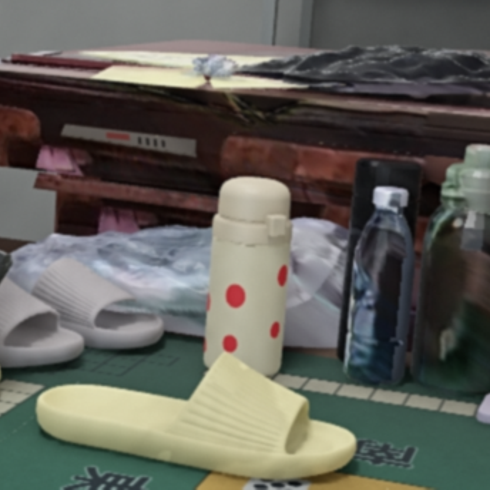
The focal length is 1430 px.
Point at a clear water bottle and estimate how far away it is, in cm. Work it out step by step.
Pixel: (369, 359)
Edge pixels: (373, 384), (389, 206)
Apparent size = √((389 - 373)² + (384 - 206)²) = 179 px
True size ≈ 16.9 cm
Depth = focal length · true size / apparent size = 1430 · 16.9 / 179 = 135.0 cm
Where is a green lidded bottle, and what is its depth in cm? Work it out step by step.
Pixel: (477, 365)
Edge pixels: (460, 395), (485, 168)
Apparent size = √((485 - 460)² + (395 - 168)²) = 228 px
True size ≈ 21.3 cm
Depth = focal length · true size / apparent size = 1430 · 21.3 / 228 = 133.6 cm
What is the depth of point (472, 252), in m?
1.308
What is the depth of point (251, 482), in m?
1.082
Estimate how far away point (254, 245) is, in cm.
132.6
